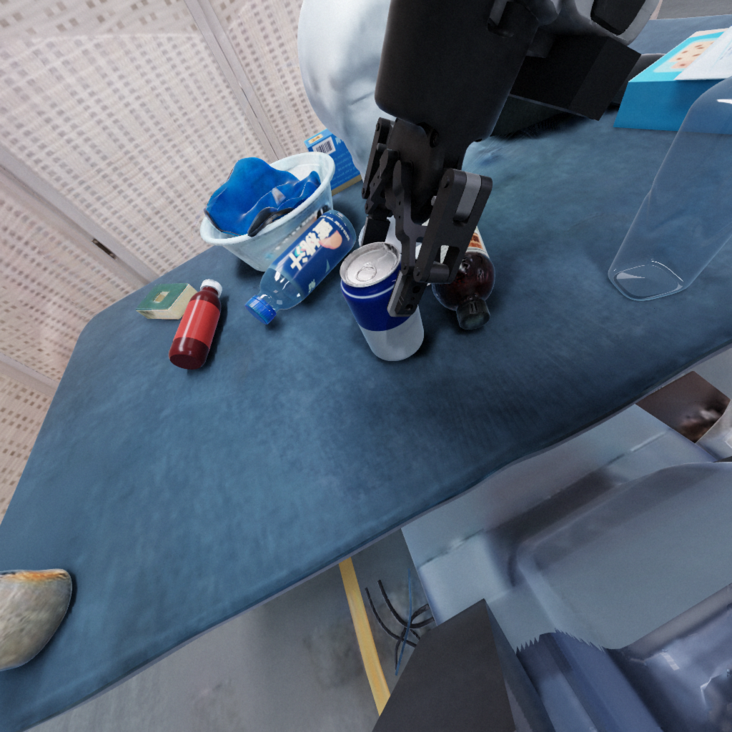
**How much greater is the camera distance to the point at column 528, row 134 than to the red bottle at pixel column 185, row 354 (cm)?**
9.2 centimeters

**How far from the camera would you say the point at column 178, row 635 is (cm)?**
23.5 centimeters

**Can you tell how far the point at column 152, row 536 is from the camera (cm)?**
29.3 centimeters

